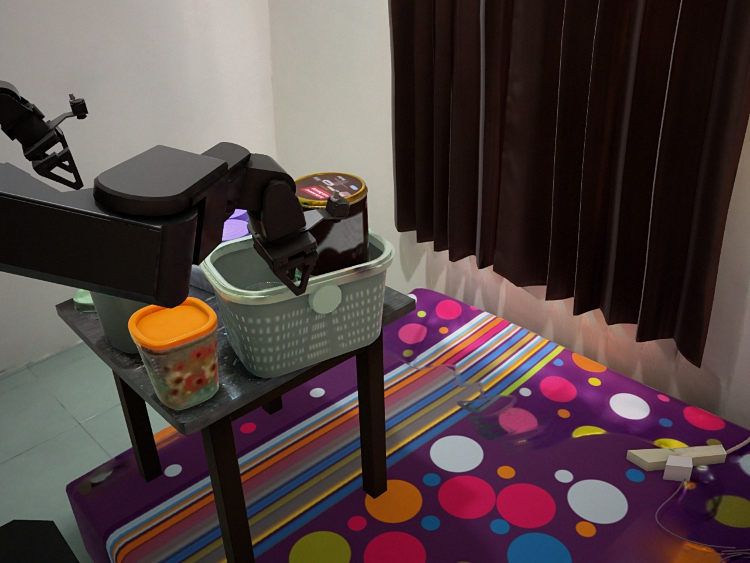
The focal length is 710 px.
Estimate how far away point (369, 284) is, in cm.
112.9
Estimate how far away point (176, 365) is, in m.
1.02
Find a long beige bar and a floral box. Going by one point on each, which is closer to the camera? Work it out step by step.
Long beige bar: at (647, 460), depth: about 157.3 cm
Floral box: at (193, 360), depth: about 102.9 cm
Comparison: 102.9 < 157.3
Answer: floral box
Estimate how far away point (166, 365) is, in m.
1.01
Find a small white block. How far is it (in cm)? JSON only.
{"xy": [685, 467], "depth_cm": 152.8}
